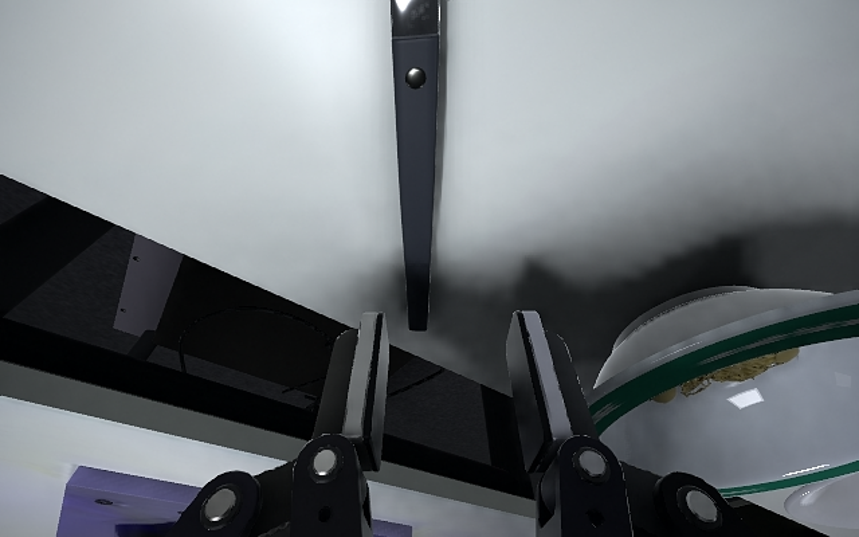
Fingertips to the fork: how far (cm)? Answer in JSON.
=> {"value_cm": 6.2}
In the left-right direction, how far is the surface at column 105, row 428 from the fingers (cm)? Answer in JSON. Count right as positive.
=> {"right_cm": -17.7}
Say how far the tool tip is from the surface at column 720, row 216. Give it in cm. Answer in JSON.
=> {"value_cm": 10.8}
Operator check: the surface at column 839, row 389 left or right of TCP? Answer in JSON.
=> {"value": "right"}
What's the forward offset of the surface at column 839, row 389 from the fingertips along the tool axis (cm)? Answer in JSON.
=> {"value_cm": 0.9}
